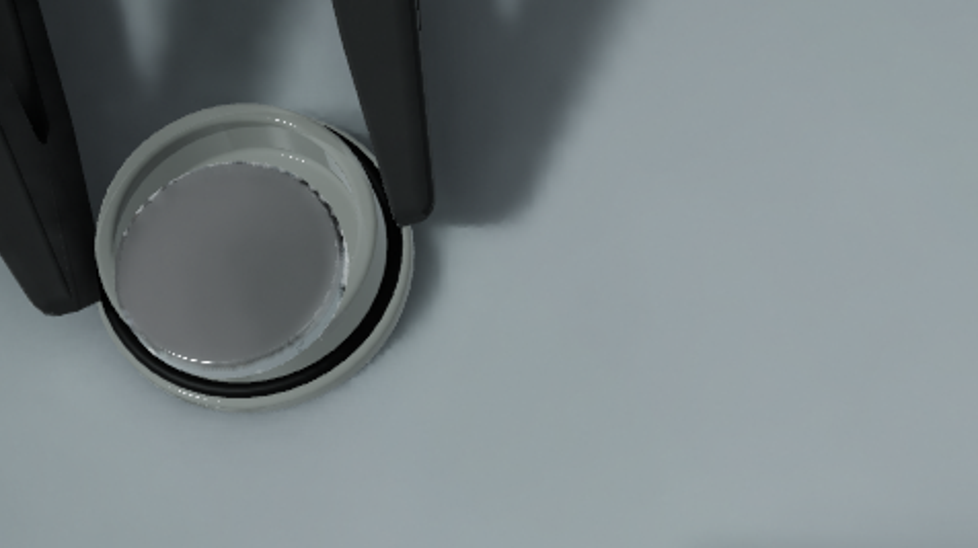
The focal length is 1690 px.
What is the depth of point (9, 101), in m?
0.141
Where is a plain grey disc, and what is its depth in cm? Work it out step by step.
Location: (264, 247)
Opposite edges: (115, 269), (346, 269)
Apparent span = 346 - 115 = 231 px
Physical span ≈ 2.0 cm
Distance from the camera = focal length · physical span / apparent span = 1690 · 2.0 / 231 = 14.6 cm
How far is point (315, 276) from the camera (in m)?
0.146
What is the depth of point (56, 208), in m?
0.147
